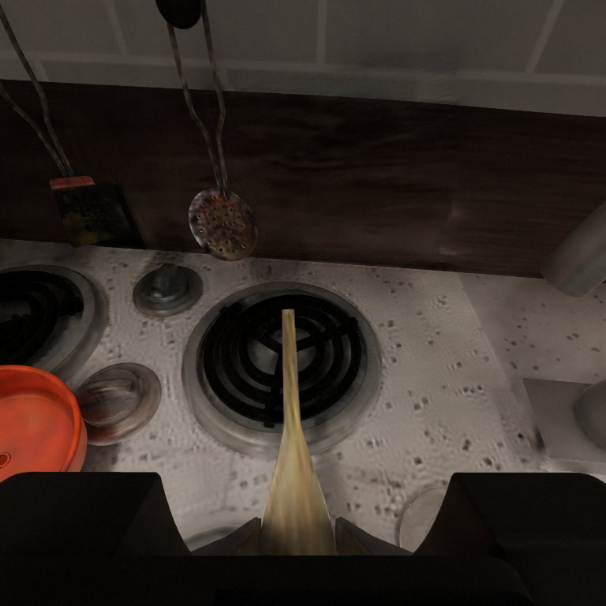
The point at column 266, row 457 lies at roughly 20 centimetres from the camera.
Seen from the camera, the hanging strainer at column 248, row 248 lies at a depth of 23 centimetres.
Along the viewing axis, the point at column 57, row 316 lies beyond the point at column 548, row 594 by 22 centimetres.
